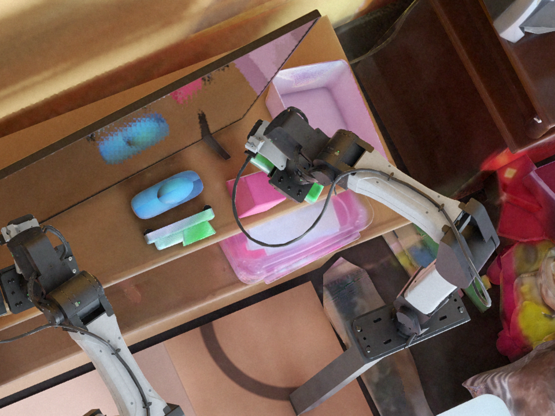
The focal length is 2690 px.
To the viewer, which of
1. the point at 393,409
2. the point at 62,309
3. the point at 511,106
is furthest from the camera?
the point at 393,409

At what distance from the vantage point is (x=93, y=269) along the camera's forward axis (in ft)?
14.645

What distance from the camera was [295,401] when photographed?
5.161 meters

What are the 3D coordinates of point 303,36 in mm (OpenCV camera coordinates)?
(40, -268, 4199)

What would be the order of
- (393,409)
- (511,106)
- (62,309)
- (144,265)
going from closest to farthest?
(62,309) → (144,265) → (511,106) → (393,409)

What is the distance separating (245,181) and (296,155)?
9.77 inches

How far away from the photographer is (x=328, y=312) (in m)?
5.245

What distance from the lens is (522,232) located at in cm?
526.7

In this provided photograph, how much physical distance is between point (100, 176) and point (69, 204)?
0.102 meters

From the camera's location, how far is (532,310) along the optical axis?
17.017ft

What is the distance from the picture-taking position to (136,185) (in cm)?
452.4

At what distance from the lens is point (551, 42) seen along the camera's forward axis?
473.5cm

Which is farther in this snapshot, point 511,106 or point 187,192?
point 511,106

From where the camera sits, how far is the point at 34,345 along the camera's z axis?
455.8 cm

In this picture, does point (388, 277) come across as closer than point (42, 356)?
No

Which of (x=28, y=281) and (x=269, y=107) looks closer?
(x=28, y=281)

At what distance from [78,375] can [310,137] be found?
1069 millimetres

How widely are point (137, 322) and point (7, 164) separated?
369 mm

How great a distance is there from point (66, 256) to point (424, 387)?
139.0 cm

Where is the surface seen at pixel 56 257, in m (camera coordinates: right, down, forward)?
(-0.320, 0.073, 3.901)

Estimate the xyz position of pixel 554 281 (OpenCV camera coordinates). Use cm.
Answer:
(53.6, 14.2, 520.1)

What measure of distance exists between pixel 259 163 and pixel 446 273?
40.7 centimetres

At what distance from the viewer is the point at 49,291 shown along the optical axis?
3900 millimetres
